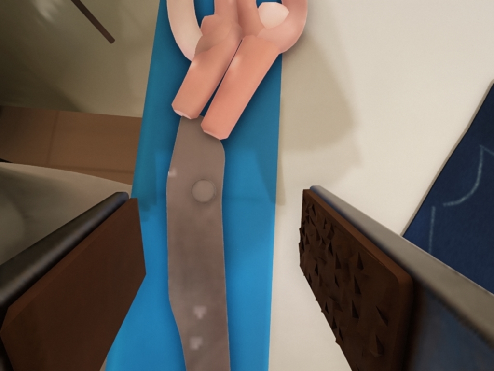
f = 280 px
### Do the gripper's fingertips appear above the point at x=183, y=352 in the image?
Yes.

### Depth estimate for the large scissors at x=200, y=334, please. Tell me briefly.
Depth: 10 cm.

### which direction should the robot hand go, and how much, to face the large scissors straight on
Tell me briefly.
1 cm left and 4 cm down, roughly.

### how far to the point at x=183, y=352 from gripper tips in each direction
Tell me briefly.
Should be 2 cm left, 5 cm down and 1 cm forward.

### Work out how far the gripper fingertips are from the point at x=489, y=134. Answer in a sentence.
It's 14 cm.

